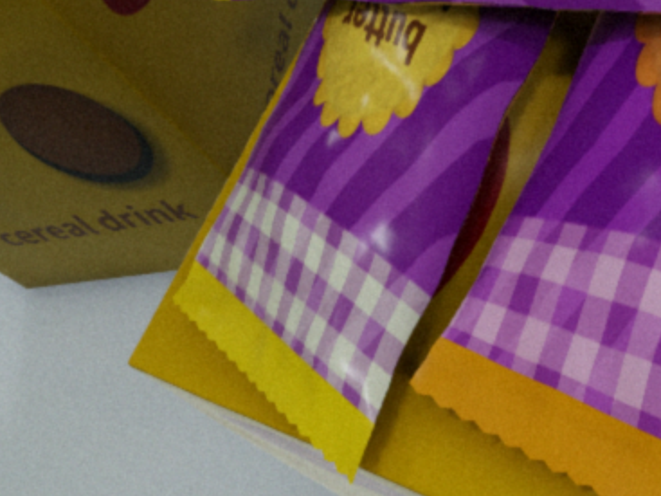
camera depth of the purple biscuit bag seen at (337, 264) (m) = 0.202
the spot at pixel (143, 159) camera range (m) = 0.349
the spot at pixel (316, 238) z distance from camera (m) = 0.207
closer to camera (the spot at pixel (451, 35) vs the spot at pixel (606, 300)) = spot at pixel (606, 300)
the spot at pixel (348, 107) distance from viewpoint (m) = 0.213
